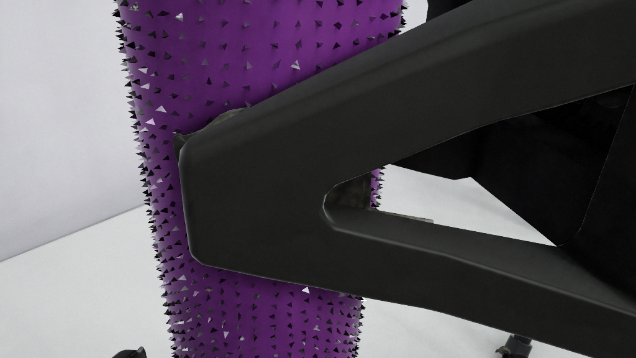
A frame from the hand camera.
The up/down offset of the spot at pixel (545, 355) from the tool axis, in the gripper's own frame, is 22.0 cm down.
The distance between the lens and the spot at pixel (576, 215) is 9.2 cm.
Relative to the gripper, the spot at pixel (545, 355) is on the right.
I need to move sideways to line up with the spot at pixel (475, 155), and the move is 4.1 cm to the right.
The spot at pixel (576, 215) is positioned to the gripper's right.
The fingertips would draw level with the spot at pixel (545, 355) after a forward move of 18.8 cm.
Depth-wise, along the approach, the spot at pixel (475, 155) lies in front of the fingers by 4.4 cm.
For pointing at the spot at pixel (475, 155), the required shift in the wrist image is up.
